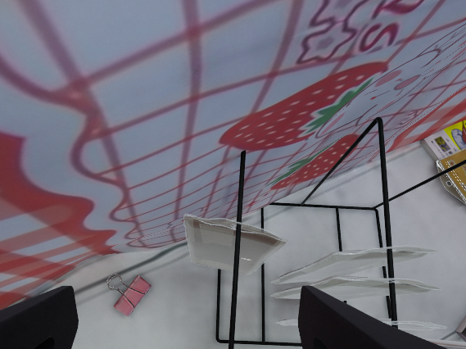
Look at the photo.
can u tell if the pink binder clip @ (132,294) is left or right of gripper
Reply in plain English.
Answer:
Horizontally, the pink binder clip is offset from the gripper to the left.
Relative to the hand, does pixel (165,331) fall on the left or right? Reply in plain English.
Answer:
For alignment with pixel (165,331), the direction of travel is left.
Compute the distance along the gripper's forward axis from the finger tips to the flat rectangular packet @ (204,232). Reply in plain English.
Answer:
The along-axis distance from the fingertips to the flat rectangular packet @ (204,232) works out to 17.7 centimeters.
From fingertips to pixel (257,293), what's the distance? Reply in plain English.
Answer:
Pixel (257,293) sits 43.1 centimeters from the gripper's fingertips.
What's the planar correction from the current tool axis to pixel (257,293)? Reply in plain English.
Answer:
To center pixel (257,293) on the tool axis, the gripper moves 7.6 centimeters to the right and 24.5 centimeters down.
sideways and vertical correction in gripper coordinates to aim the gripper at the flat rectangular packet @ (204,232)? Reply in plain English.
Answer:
The in-plane displacement from the gripper axis to the flat rectangular packet @ (204,232) amounts to 0.1 centimeters to the right and 6.2 centimeters down.
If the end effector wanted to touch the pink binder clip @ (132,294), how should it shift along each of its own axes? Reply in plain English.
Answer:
In the gripper's frame, the offset from the fingertips to the pink binder clip @ (132,294) is 10.7 centimeters to the left, 23.4 centimeters down and 32.8 centimeters forward.
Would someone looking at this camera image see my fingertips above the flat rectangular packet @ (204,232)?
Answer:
No.
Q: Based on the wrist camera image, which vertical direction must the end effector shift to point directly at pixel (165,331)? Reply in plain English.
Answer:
For the fingers to point right at pixel (165,331), the wrist-cam view says move down.
